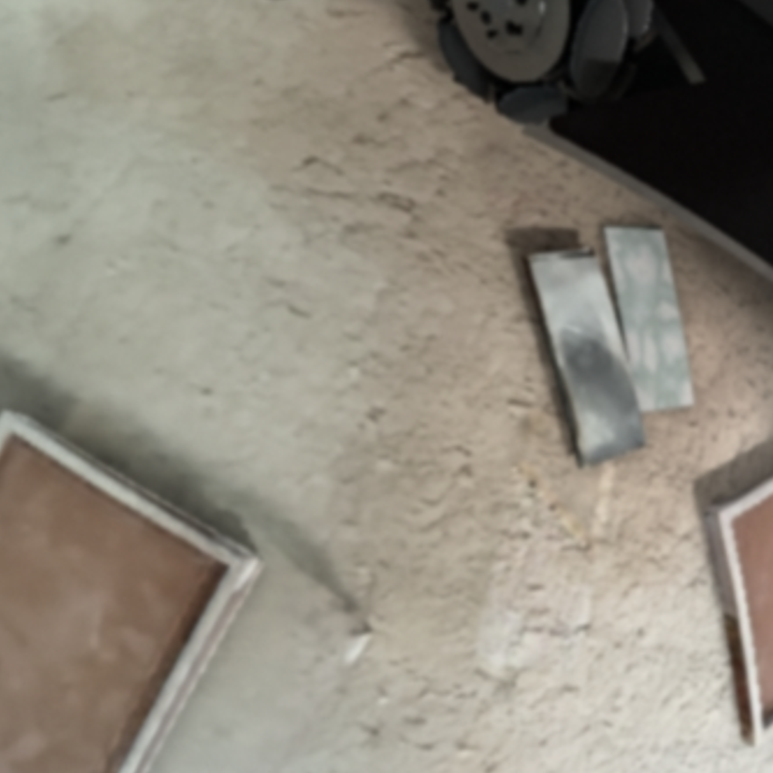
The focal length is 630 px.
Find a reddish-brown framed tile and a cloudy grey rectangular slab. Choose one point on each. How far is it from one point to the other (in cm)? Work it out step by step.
Reddish-brown framed tile: pixel (769, 630), depth: about 38.4 cm
Cloudy grey rectangular slab: pixel (574, 349), depth: about 33.7 cm
Gap across the image: about 24.9 cm
Depth gap = 38.4 - 33.7 = 4.7 cm
Straight-line distance = sqrt(gap across the image^2 + depth gap^2) = sqrt(24.9^2 + 4.7^2) = 25.3 cm
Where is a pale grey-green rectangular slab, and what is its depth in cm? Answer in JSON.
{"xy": [644, 284], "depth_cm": 36.2}
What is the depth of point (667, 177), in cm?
21.3
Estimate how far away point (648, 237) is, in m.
0.364
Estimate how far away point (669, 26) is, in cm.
22.1
